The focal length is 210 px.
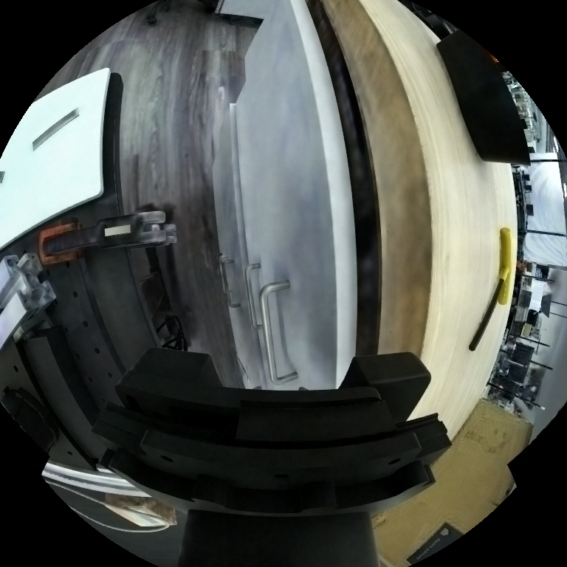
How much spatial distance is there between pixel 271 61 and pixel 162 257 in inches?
31.59

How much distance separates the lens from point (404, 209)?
0.10 metres

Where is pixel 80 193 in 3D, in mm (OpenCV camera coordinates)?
(-163, -73, 105)

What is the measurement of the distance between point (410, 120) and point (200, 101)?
1.06m

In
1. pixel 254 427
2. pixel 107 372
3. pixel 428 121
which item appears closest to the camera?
pixel 254 427

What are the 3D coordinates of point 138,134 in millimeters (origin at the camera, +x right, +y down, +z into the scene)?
(-619, -635, 602)

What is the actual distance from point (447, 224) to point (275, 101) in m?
0.17

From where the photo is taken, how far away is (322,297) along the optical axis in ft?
0.48

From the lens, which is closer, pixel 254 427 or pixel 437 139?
pixel 254 427

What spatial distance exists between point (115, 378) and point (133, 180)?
2.798 ft

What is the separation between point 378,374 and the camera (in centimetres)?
4.3

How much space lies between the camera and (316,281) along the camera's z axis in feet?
0.49

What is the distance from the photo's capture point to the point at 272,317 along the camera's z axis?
0.25 m

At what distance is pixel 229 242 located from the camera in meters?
0.46

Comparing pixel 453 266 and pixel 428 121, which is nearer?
pixel 428 121

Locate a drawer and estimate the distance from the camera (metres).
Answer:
(298, 136), 0.129 metres

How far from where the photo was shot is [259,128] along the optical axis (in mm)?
186

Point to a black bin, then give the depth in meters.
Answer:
(484, 151), 0.108 meters

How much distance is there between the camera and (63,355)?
0.10 metres
